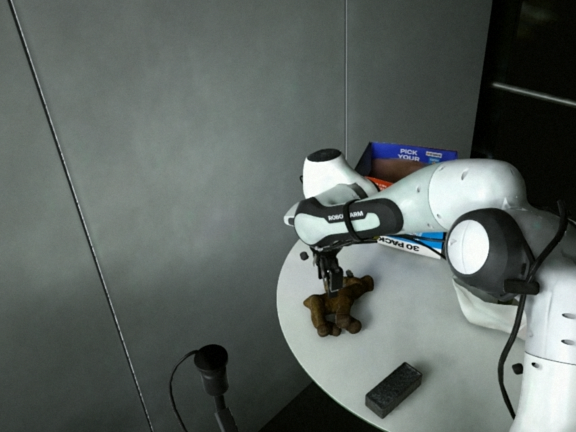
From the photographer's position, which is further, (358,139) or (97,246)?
(358,139)

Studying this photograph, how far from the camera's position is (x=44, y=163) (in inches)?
48.01

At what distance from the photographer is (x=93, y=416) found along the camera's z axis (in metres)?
1.610

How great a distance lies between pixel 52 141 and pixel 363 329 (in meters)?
0.810

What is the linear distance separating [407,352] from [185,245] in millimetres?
702

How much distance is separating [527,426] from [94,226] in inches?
41.43

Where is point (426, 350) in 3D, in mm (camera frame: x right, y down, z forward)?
(306, 298, 1261)

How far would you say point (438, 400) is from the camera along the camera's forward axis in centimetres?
115.5

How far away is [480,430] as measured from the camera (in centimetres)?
109.6

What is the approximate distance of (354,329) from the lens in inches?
50.75

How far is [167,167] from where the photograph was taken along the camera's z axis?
147.3 cm

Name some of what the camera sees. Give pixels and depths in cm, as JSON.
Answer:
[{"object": "dark grey eraser", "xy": [383, 402], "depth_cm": 112.3}]

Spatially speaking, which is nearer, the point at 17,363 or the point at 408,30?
the point at 17,363

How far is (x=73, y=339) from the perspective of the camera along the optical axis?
1.455 meters

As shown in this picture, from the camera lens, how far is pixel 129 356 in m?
1.625

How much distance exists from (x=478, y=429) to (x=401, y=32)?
1.408 meters

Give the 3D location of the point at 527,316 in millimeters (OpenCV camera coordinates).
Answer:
(294, 124, 704)

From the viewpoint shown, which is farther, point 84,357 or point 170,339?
point 170,339
